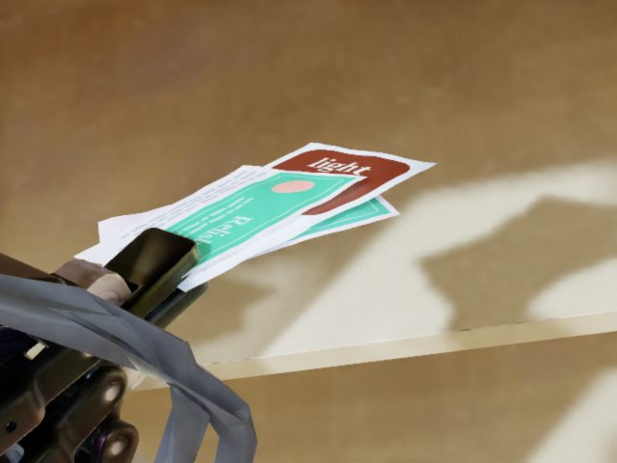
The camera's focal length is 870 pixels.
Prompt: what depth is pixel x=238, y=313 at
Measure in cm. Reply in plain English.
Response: In camera coordinates, pixel x=238, y=313 has a depth of 42.9 centimetres.

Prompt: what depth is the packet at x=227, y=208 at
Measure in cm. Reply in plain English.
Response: In camera coordinates, the packet at x=227, y=208 has a depth of 27.3 centimetres.

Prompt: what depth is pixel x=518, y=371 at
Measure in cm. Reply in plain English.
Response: In camera coordinates, pixel x=518, y=371 has a depth of 73.0 centimetres.

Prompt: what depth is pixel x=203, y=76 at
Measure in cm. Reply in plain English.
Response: In camera coordinates, pixel x=203, y=76 has a depth of 55.4 centimetres.

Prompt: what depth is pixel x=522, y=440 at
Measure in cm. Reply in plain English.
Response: In camera coordinates, pixel x=522, y=440 has a depth of 69.4 centimetres.

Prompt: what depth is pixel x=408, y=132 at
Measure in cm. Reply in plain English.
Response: In camera coordinates, pixel x=408, y=132 has a depth of 46.4 centimetres.

